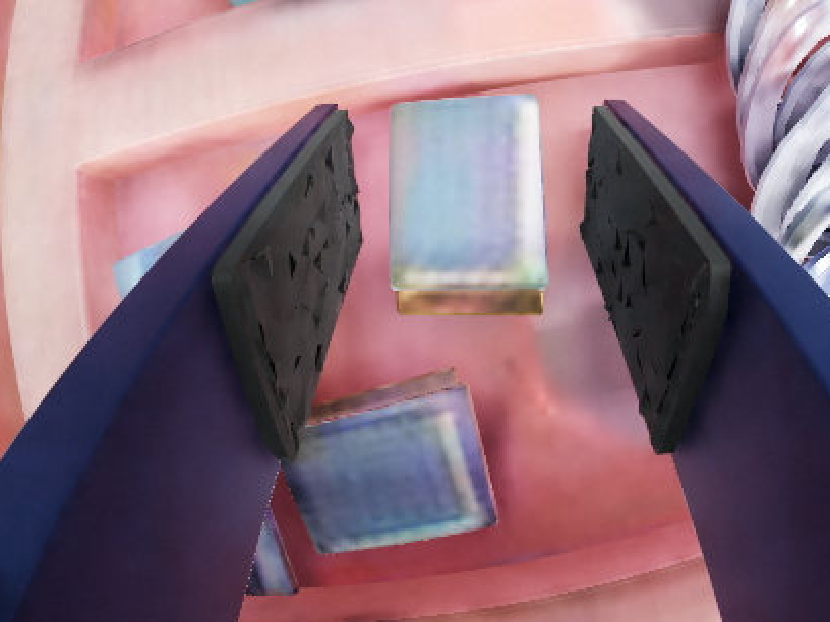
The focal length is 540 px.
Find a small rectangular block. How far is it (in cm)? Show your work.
Position in the image: (448, 167)
Edges: (468, 97), (468, 315)
Span in the image = 315 - 97 = 218 px
Physical span ≈ 3.9 cm
Depth = focal length · physical span / span in the image = 540 · 3.9 / 218 = 9.7 cm
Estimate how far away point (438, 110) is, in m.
0.096
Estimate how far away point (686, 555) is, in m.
0.083
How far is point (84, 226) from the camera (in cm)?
8.5
